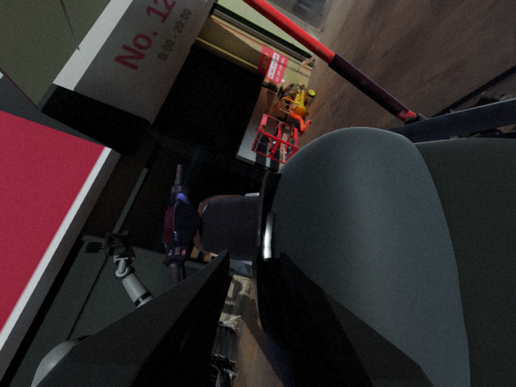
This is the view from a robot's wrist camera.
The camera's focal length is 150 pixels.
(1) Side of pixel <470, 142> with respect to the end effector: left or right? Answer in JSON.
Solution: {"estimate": "right"}
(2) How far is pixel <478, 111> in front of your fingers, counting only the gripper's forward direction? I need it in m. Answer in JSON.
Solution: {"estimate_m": 0.09}
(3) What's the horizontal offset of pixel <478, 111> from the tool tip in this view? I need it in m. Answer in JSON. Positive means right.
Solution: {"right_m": 0.22}
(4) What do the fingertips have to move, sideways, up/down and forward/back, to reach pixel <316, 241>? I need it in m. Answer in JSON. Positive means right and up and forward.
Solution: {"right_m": 0.05, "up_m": 0.00, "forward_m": 0.02}
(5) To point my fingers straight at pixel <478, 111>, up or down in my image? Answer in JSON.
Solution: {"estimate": "up"}
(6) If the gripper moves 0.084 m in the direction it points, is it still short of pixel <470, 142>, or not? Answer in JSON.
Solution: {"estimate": false}
